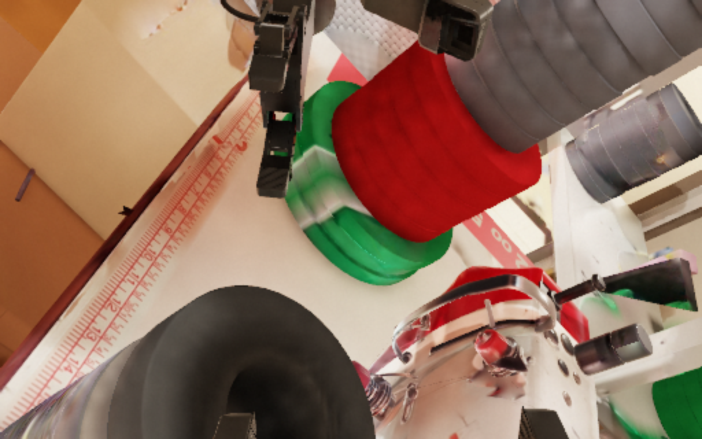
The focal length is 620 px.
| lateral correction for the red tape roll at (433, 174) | right |
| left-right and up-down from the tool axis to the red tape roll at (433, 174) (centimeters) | 5.5 to the right, 4.9 down |
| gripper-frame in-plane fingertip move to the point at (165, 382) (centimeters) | 7.5 to the left, 1.6 down |
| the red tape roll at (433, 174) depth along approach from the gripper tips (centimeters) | 37.6 |
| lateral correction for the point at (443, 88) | right |
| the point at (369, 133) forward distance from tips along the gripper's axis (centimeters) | 40.9 |
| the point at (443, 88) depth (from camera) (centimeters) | 51.1 |
